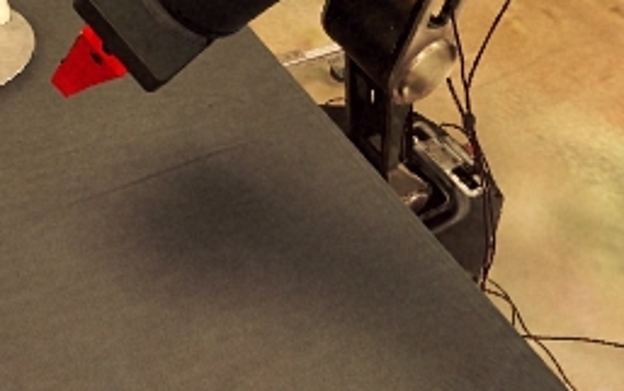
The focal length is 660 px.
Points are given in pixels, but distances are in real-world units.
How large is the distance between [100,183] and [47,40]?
6.70 inches

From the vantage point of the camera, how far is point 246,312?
428 millimetres

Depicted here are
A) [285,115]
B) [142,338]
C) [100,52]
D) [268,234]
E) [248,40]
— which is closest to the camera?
[100,52]

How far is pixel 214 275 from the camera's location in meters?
0.441

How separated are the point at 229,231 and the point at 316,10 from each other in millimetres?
1880

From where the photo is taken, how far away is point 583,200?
185.5 centimetres

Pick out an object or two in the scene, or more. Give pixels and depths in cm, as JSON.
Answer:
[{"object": "silver carrier", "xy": [3, 37], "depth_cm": 53.7}]

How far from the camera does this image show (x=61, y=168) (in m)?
0.473

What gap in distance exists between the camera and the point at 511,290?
1613 mm

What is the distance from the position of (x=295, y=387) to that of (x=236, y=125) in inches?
8.59

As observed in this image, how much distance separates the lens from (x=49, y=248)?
1.414ft

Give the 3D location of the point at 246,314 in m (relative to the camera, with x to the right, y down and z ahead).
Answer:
(-0.042, 0.073, 0.427)

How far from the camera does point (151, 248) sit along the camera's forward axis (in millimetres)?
445

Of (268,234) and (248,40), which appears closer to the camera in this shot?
(268,234)

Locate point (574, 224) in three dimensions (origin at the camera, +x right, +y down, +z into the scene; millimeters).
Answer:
(696, 71, 1789)

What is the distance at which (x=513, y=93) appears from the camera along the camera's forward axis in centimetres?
211.6

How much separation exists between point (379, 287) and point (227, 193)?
12.8 centimetres

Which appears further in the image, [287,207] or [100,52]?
[287,207]
